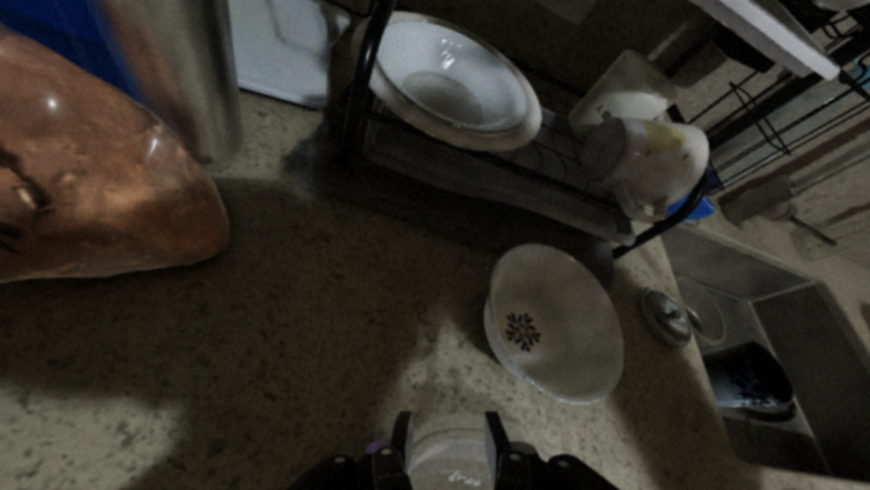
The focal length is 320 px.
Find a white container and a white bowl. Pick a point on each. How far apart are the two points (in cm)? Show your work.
White container: at (672, 148), depth: about 36.2 cm
White bowl: at (563, 318), depth: about 35.4 cm
Gap across the image: about 22.8 cm
Depth gap = 36.2 - 35.4 = 0.8 cm
Straight-line distance = sqrt(gap across the image^2 + depth gap^2) = sqrt(22.8^2 + 0.8^2) = 22.8 cm
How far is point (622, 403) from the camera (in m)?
0.351
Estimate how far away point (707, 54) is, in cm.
48.4
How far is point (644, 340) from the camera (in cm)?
41.3
